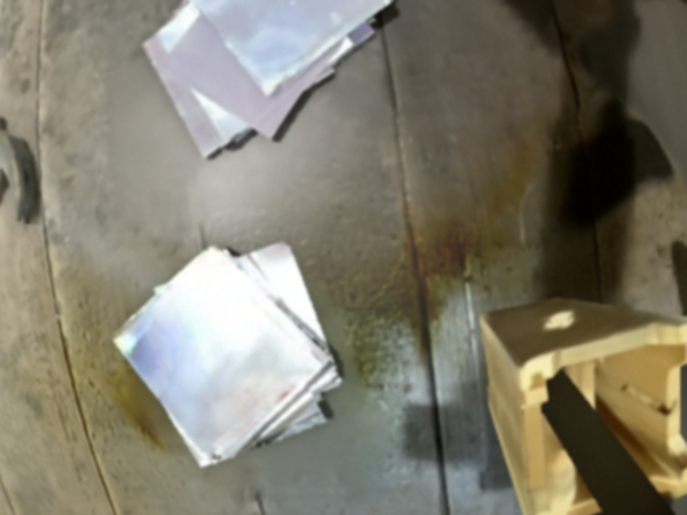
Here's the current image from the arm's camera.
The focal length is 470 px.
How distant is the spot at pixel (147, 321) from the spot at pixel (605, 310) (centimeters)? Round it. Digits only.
32
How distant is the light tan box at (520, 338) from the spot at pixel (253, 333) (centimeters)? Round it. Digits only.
19
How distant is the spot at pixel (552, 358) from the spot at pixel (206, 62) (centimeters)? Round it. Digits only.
31
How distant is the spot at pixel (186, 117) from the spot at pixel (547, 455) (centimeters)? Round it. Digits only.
35
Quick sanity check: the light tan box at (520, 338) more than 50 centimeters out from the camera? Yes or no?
no
